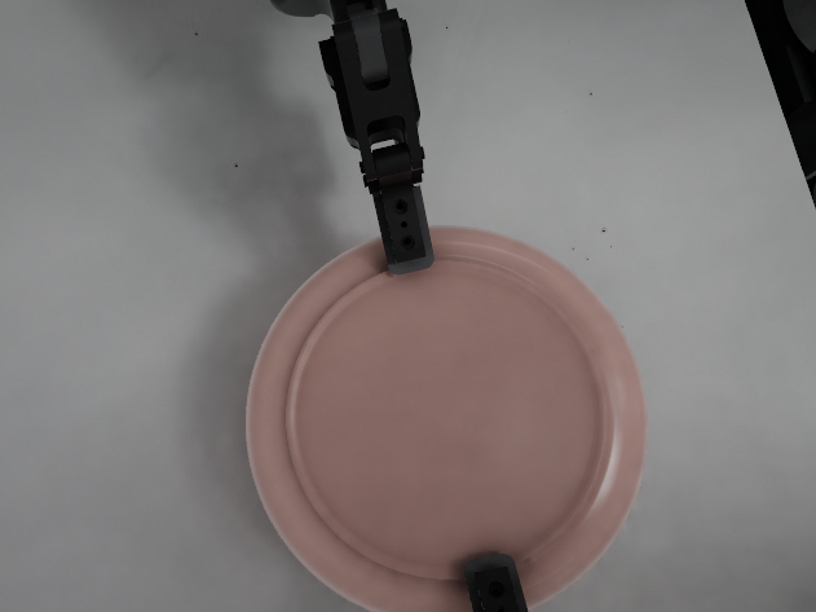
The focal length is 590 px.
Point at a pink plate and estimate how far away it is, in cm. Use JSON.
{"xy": [395, 373], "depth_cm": 27.9}
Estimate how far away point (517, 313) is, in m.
0.28
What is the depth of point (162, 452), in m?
0.39
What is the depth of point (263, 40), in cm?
42.7
